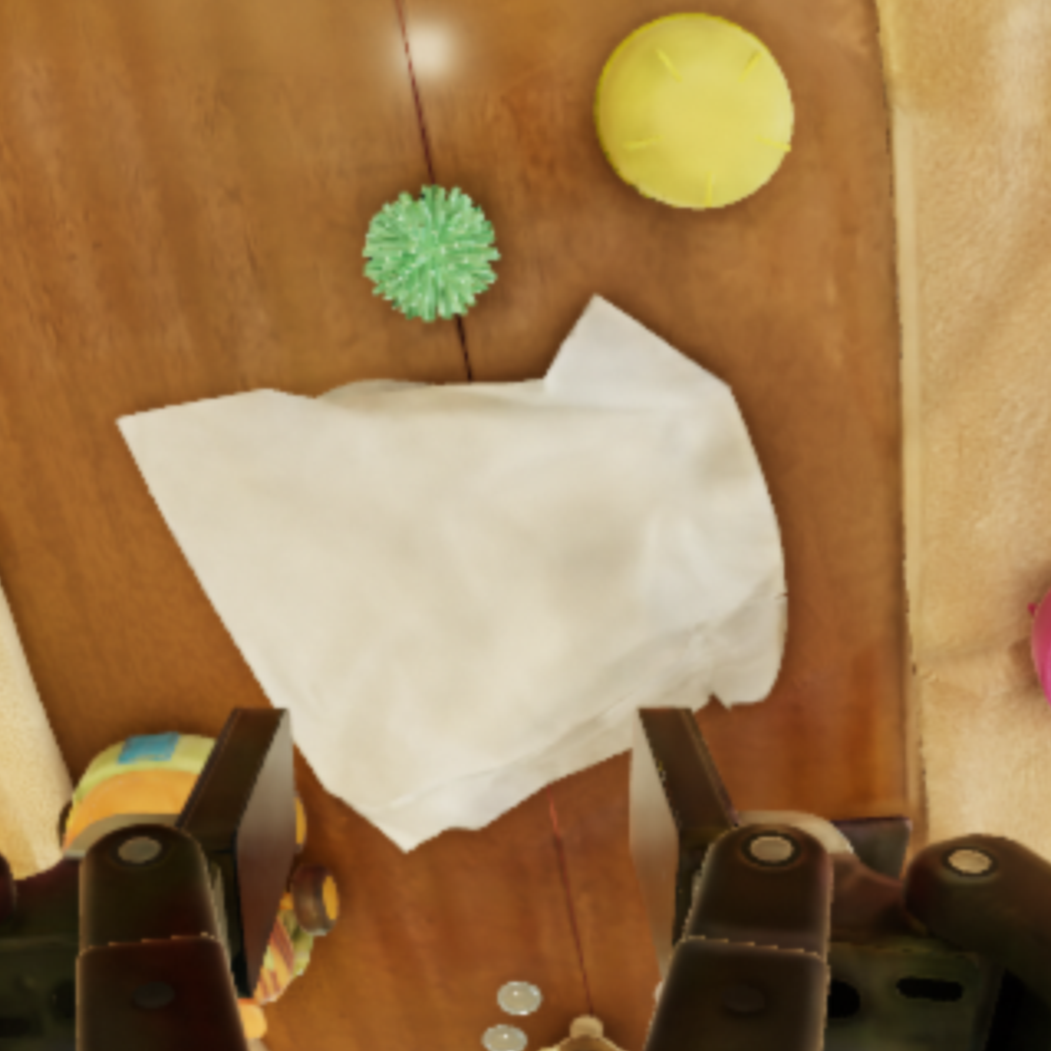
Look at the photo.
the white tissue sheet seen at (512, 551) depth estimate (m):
0.377
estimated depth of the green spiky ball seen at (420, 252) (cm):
31.6
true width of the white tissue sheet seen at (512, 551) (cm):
19.4
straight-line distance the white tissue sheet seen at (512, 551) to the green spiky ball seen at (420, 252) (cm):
11.2
